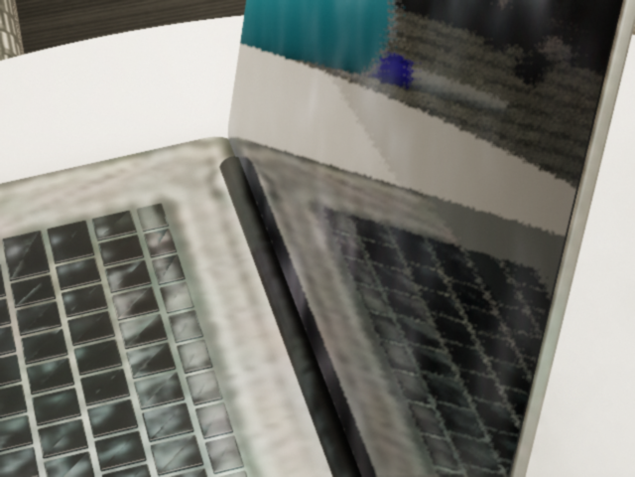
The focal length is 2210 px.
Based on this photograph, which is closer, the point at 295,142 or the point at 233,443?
the point at 233,443

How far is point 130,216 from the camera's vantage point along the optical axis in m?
0.842

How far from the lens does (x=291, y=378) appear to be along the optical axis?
74.4 centimetres

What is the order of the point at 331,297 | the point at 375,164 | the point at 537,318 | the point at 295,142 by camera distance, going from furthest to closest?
the point at 295,142
the point at 331,297
the point at 375,164
the point at 537,318

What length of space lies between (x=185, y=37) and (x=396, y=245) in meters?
0.345

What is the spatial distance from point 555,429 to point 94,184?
9.29 inches

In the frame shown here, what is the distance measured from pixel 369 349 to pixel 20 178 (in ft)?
0.851

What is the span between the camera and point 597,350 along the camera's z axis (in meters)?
0.753

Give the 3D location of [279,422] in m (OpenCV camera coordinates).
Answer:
(-0.013, 0.060, 0.725)

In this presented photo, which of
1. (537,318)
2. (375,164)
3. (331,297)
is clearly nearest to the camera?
(537,318)

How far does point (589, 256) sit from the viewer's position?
80.0cm

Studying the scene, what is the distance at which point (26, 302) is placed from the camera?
31.56 inches

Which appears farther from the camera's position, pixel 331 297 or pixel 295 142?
pixel 295 142

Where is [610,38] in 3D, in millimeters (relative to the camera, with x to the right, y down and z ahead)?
(67, -46, 505)

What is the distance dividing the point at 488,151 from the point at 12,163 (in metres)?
0.368

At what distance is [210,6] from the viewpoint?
8.828 feet

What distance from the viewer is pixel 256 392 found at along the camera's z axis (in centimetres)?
74.0

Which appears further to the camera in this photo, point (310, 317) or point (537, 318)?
point (310, 317)

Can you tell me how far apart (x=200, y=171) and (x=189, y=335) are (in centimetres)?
11.1

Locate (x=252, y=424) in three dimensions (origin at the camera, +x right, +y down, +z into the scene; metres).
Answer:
(-0.021, 0.061, 0.726)

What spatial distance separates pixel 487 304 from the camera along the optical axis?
0.582 metres

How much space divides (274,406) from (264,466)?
1.21 inches

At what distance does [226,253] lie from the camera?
813mm
